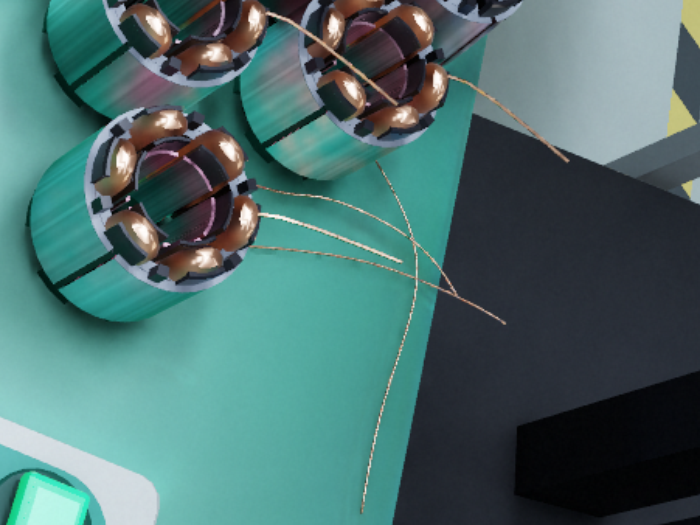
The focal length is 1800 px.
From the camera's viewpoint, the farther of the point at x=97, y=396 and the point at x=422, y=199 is the point at x=422, y=199.
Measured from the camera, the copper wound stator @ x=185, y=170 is 0.354 metres away.
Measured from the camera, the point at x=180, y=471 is 0.364 metres away.
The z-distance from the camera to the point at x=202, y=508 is 0.365 metres.
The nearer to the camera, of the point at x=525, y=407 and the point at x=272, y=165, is the point at x=272, y=165.
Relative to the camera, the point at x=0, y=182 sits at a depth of 0.358 metres.
